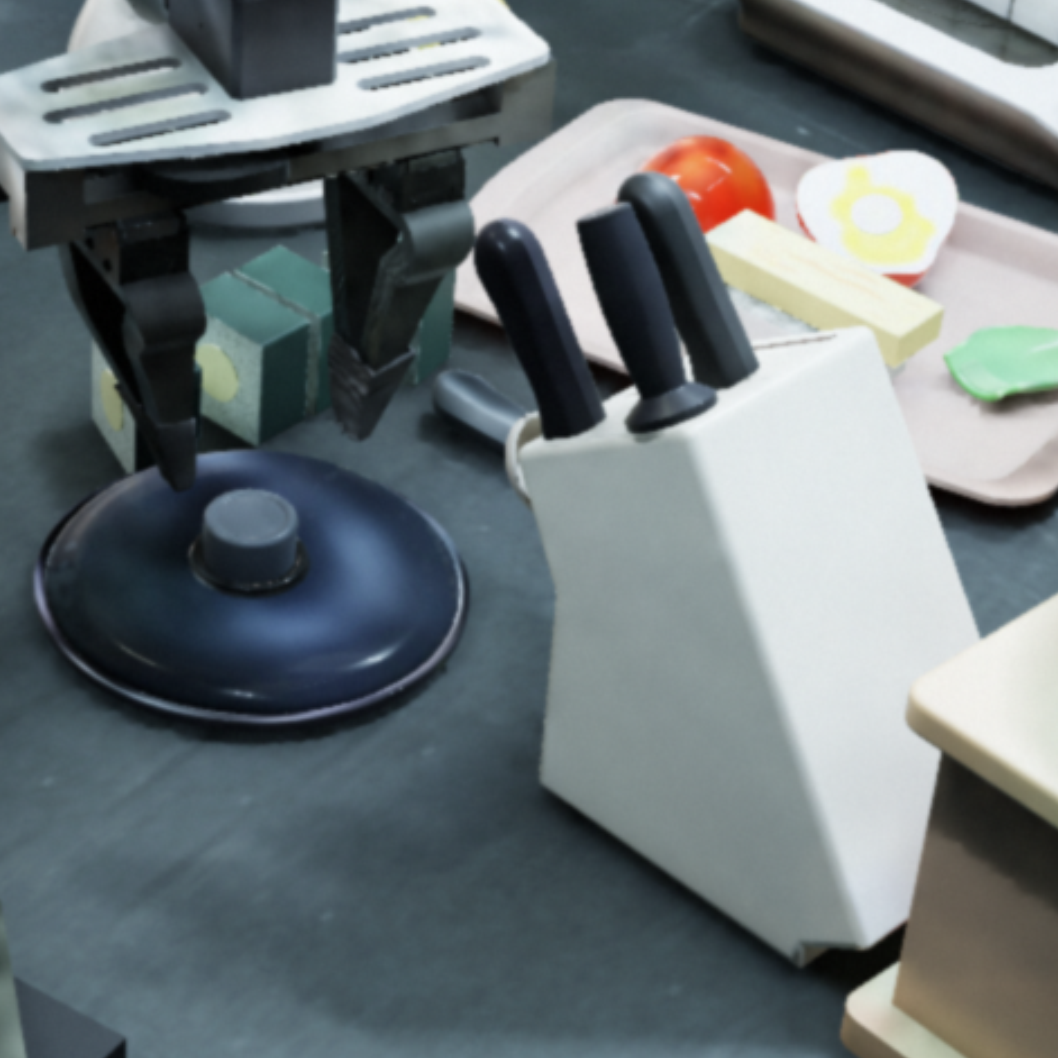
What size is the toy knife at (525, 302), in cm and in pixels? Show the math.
True size ≈ 5.7 cm
Edges: (493, 220), (579, 435)
Apparent size = sqrt((579 - 493)^2 + (435 - 220)^2) = 232 px
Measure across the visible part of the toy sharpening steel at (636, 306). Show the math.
True size ≈ 5.4 cm
Edges: (603, 207), (676, 424)
Apparent size = sqrt((676 - 603)^2 + (424 - 207)^2) = 229 px
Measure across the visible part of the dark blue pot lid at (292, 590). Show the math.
True size ≈ 12.2 cm
Edges: (33, 590), (468, 590)
Apparent size = 468 - 33 = 435 px
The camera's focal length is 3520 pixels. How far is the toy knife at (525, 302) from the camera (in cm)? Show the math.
Distance from the camera = focal length * true size / apparent size = 3520 * 5.7 / 232 = 86.5 cm
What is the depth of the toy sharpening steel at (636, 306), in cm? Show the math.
Distance from the camera = focal length * true size / apparent size = 3520 * 5.4 / 229 = 83.0 cm
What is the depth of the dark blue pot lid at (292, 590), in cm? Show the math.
Distance from the camera = focal length * true size / apparent size = 3520 * 12.2 / 435 = 98.7 cm
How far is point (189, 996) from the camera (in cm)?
86.7
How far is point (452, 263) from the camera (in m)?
0.928
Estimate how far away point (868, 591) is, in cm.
86.7
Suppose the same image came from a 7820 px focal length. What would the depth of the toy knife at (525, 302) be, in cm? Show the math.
Distance from the camera = focal length * true size / apparent size = 7820 * 5.7 / 232 = 192.1 cm
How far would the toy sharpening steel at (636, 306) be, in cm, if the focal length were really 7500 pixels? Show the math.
Distance from the camera = focal length * true size / apparent size = 7500 * 5.4 / 229 = 176.9 cm
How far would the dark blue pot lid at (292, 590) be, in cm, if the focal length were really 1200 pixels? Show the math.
Distance from the camera = focal length * true size / apparent size = 1200 * 12.2 / 435 = 33.7 cm
